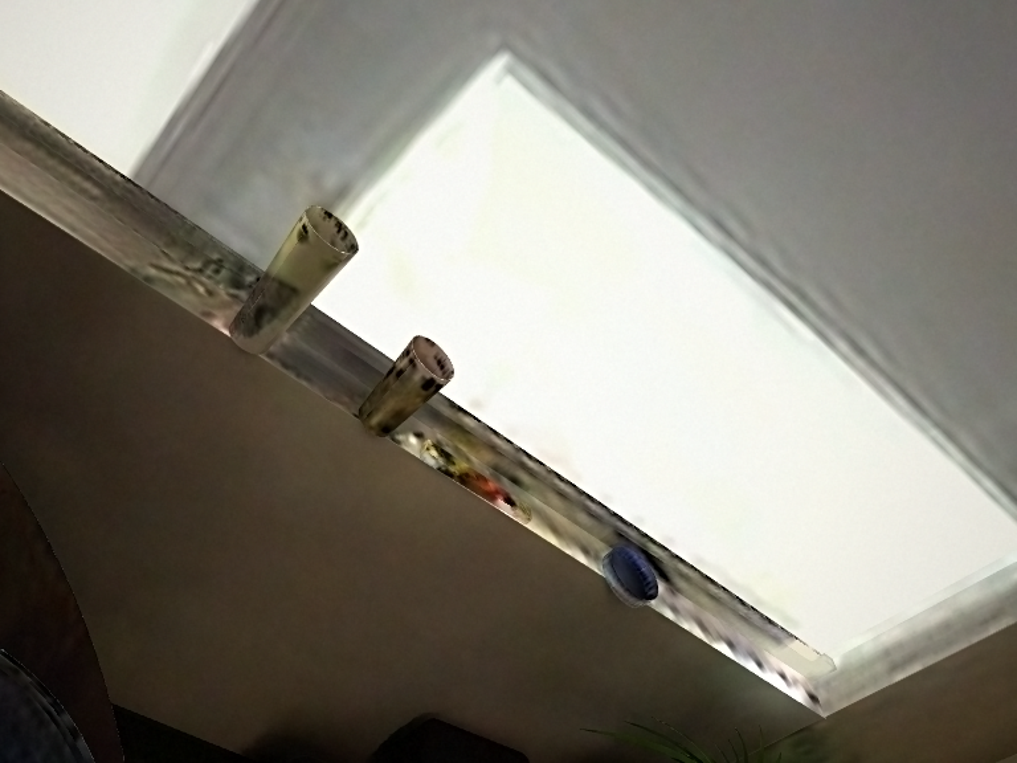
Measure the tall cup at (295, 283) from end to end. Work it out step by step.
Physical size ≈ 17.7 cm
Edges: (250, 352), (339, 218)
Size in the image = sqrt((339 - 250)^2 + (352 - 218)^2) = 161 px
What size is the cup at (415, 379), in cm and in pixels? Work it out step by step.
Physical size ≈ 12.8 cm
Edges: (374, 434), (440, 347)
Size in the image = sqrt((440 - 374)^2 + (434 - 347)^2) = 109 px
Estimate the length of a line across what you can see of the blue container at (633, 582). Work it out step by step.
Physical size ≈ 9.3 cm
Edges: (610, 551), (648, 602)
Size in the image = sqrt((648 - 610)^2 + (602 - 551)^2) = 64 px
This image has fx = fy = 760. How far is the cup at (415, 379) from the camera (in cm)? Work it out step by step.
Distance = focal length * physical size / size in the image = 760 * 12.8 / 109 = 89.2 cm
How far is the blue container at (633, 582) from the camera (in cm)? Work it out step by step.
Distance = focal length * physical size / size in the image = 760 * 9.3 / 64 = 110.4 cm
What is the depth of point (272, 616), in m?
1.102
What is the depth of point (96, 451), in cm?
92.0
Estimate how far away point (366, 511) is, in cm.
98.0
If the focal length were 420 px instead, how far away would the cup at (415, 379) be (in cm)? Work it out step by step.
Distance = focal length * physical size / size in the image = 420 * 12.8 / 109 = 49.3 cm
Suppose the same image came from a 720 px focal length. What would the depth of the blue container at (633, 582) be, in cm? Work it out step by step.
Distance = focal length * physical size / size in the image = 720 * 9.3 / 64 = 104.6 cm
